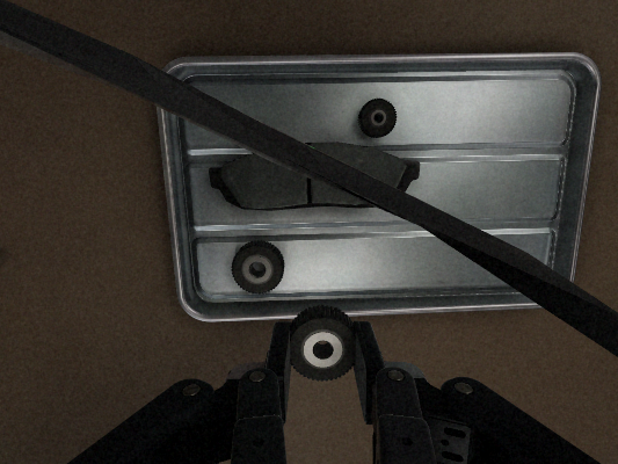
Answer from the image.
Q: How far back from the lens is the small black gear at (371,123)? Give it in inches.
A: approximately 7.5 inches
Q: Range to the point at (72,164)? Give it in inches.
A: approximately 8.1 inches
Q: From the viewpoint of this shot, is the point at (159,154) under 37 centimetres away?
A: yes
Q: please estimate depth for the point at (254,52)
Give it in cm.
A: approximately 19.3 centimetres
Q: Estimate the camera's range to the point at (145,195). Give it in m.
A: approximately 0.210 metres
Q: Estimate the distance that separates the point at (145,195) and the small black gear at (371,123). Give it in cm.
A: approximately 13.9 centimetres
